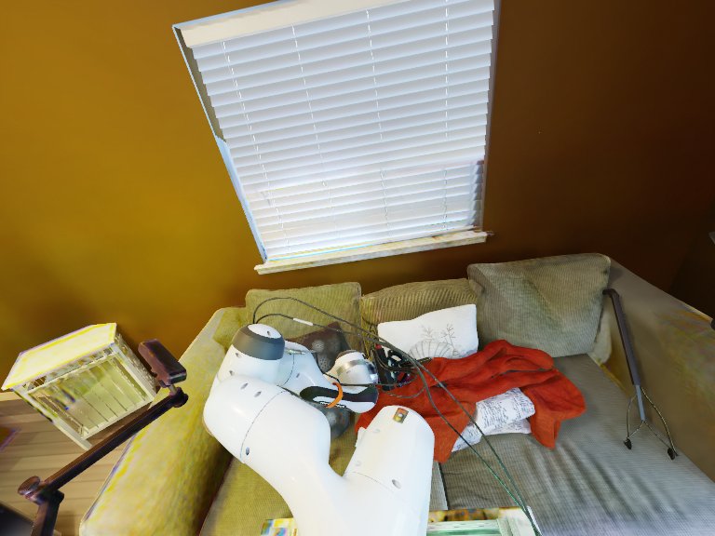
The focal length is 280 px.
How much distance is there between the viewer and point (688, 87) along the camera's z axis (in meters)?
1.155

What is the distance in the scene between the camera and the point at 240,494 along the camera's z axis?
1.017m

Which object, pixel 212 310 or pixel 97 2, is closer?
pixel 97 2

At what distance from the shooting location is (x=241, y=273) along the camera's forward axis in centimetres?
164.8

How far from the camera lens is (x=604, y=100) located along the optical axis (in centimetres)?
118.2

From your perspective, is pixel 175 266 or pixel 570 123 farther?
pixel 175 266

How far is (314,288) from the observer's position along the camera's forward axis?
4.415 feet

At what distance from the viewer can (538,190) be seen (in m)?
1.376

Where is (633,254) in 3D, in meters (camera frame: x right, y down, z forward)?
(1.540, -0.075, 1.546)

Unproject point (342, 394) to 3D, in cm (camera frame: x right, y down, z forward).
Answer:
(-4.0, 33.2, 72.8)

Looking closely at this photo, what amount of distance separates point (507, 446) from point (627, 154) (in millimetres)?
1402

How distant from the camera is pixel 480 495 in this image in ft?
2.970

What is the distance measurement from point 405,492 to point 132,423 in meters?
0.606

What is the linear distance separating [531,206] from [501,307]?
1.945ft

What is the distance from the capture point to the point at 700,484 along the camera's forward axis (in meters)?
0.838

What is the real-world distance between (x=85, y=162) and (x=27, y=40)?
46.2 centimetres

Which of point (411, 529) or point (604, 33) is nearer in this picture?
point (411, 529)

